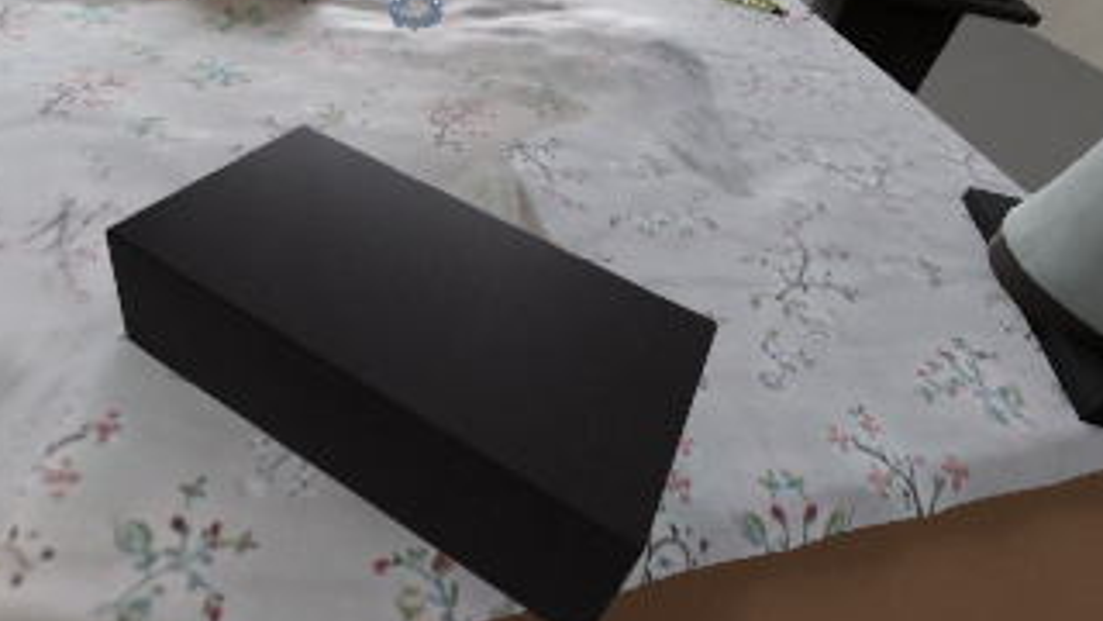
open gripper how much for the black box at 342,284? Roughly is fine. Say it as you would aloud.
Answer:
Eleven centimetres.
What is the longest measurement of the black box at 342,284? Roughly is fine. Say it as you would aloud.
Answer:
Eighteen centimetres.
